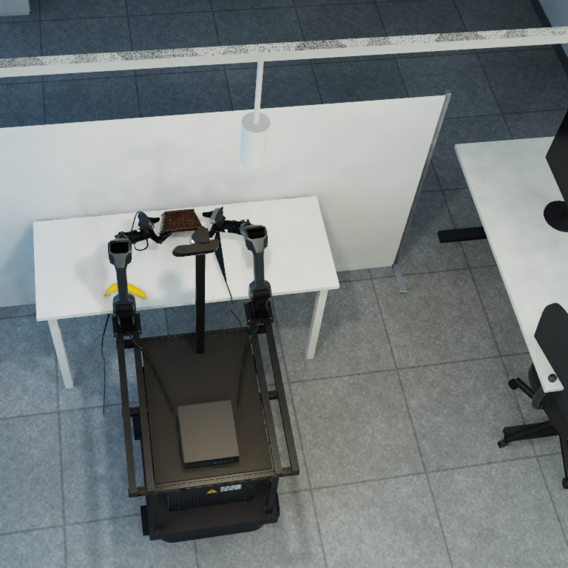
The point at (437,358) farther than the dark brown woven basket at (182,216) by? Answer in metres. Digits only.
0.87

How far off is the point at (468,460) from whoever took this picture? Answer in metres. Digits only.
4.62

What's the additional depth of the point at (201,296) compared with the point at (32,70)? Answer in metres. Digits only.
1.45

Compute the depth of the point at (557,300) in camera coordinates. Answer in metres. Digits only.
4.33

